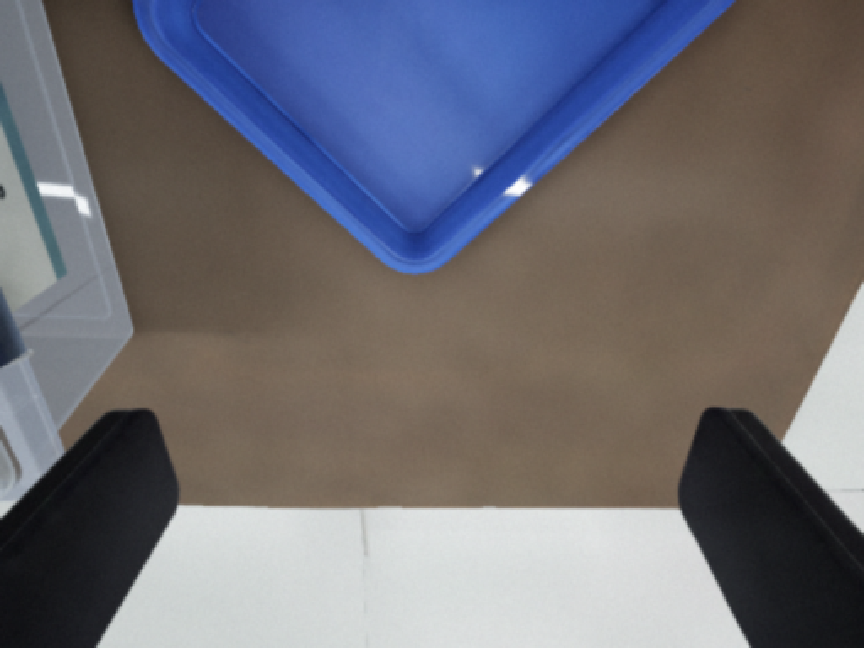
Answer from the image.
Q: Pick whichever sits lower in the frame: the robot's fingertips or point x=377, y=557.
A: Point x=377, y=557.
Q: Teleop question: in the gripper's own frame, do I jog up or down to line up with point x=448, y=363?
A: down
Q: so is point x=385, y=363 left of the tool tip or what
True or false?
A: True.
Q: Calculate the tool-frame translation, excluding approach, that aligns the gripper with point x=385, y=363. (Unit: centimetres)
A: left 4, down 20
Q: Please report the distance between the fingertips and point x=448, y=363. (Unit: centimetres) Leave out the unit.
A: 38
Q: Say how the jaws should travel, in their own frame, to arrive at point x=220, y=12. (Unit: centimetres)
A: left 14, up 9, forward 31
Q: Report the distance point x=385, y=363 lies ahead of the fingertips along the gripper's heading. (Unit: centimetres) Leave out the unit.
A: 32
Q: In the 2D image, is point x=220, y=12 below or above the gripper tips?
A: Above.
